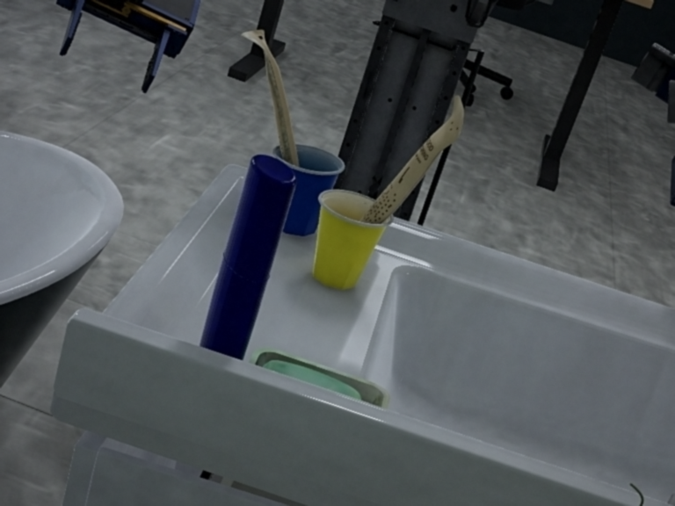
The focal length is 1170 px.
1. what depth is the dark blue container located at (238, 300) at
The image puts the dark blue container located at (238, 300) at a depth of 0.870m.
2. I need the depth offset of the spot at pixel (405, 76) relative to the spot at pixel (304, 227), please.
The spot at pixel (405, 76) sits deeper in the scene than the spot at pixel (304, 227), by 0.600m.
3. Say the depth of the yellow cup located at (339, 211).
From the look of it, the yellow cup located at (339, 211) is 1.158m from the camera.
